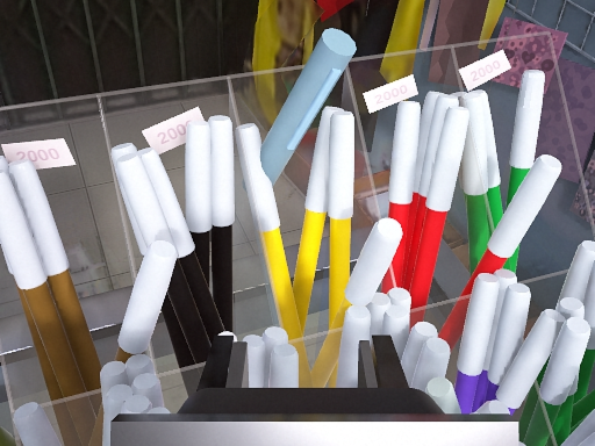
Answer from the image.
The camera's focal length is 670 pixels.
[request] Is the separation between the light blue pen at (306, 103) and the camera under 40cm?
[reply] Yes
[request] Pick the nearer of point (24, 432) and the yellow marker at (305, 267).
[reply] point (24, 432)
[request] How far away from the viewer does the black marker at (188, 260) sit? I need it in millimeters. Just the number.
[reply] 242
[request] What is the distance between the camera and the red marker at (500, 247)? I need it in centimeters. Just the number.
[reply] 23.7
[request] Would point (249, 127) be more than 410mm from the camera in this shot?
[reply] No
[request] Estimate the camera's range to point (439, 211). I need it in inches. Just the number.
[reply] 10.3
